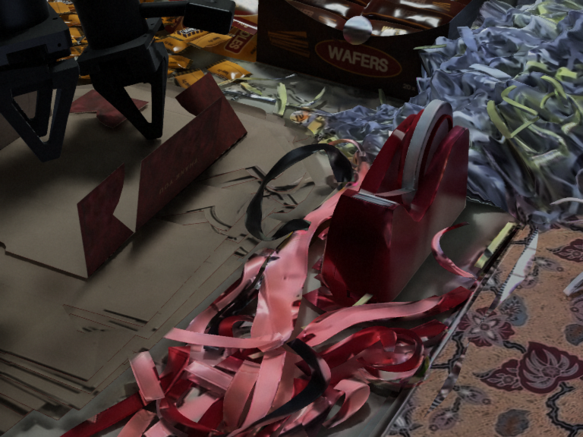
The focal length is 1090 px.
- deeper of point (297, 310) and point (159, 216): point (159, 216)
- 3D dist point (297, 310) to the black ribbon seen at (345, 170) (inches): 8.6
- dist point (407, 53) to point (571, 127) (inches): 8.6
